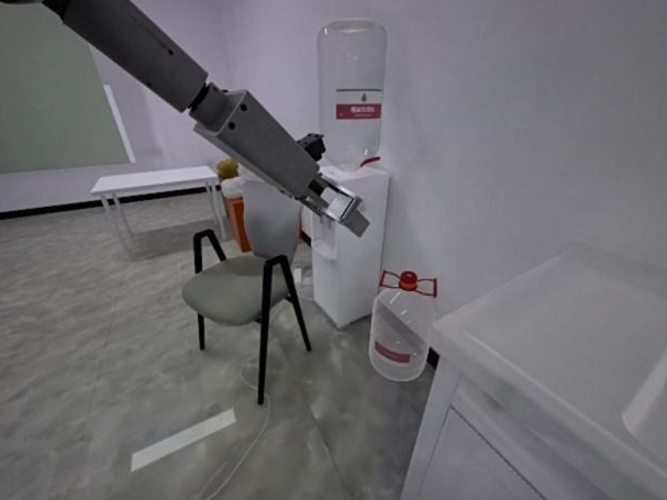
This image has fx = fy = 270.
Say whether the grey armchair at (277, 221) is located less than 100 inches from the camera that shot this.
yep
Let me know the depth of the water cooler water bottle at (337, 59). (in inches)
Depth: 38.5 inches.
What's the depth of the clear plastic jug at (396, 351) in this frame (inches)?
The clear plastic jug at (396, 351) sits about 44.3 inches away.
